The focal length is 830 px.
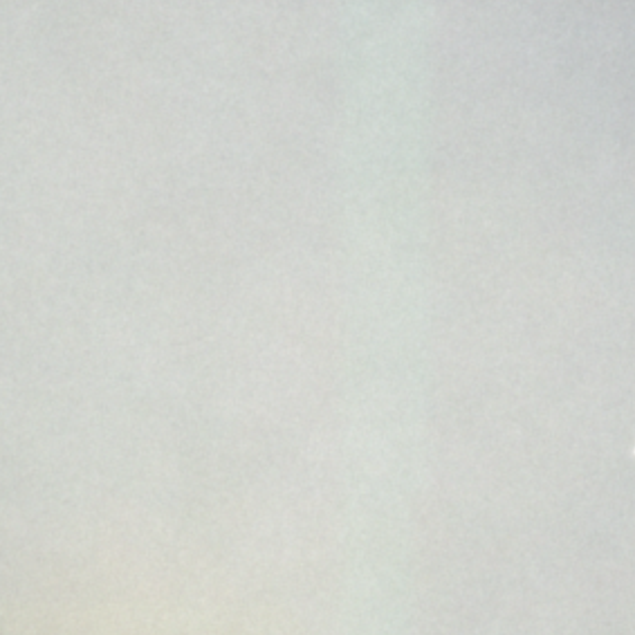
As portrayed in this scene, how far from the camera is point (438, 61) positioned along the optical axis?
0.11 meters

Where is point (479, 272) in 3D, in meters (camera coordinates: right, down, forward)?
(0.020, -0.005, 0.112)

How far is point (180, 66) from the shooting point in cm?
10.1

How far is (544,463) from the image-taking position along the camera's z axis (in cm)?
11.8

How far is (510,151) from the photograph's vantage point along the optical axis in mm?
110

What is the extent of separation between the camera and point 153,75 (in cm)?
10.1

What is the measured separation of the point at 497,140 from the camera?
0.360ft

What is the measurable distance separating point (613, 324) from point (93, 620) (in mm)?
80

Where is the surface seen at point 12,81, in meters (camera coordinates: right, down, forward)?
(-0.037, -0.029, 0.098)

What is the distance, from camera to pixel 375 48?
0.10m

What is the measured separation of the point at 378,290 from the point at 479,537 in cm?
3.7

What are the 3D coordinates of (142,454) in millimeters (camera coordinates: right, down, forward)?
(-23, 18, 108)

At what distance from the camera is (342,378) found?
11.1cm

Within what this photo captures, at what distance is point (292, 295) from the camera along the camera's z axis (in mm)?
108
